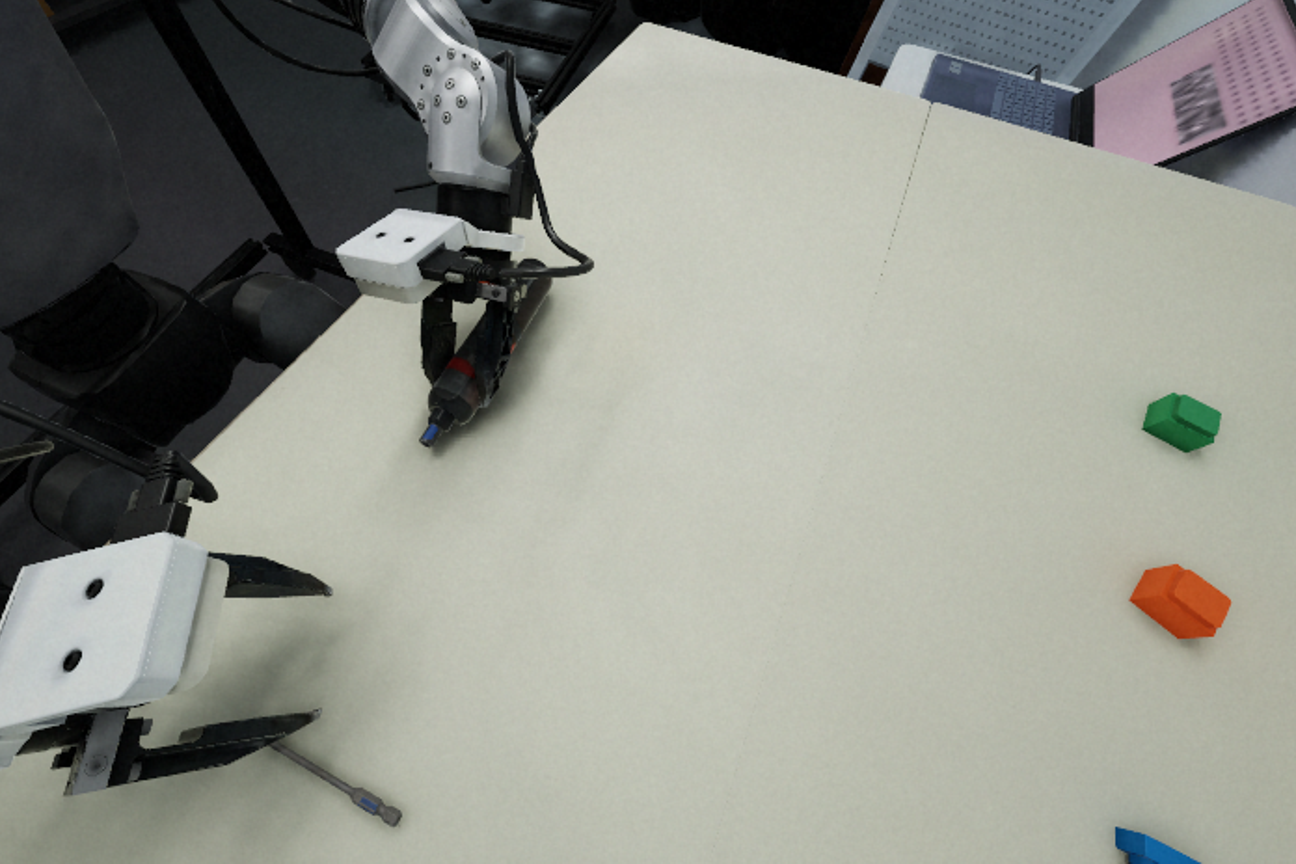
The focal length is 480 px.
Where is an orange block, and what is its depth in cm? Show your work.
Position in the image: (1190, 600)
Opposite edges: (1162, 627), (1198, 576)
Apparent size = √((1198 - 1162)² + (627 - 576)²) = 62 px
Physical size ≈ 3.8 cm
Distance = focal length · physical size / apparent size = 480 · 3.8 / 62 = 29.4 cm
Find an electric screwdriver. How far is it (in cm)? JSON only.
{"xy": [453, 384], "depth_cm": 33.6}
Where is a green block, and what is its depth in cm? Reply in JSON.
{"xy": [1172, 427], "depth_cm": 36.7}
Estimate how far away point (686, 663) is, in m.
0.286
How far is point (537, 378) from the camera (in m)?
0.379
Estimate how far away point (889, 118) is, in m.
0.583
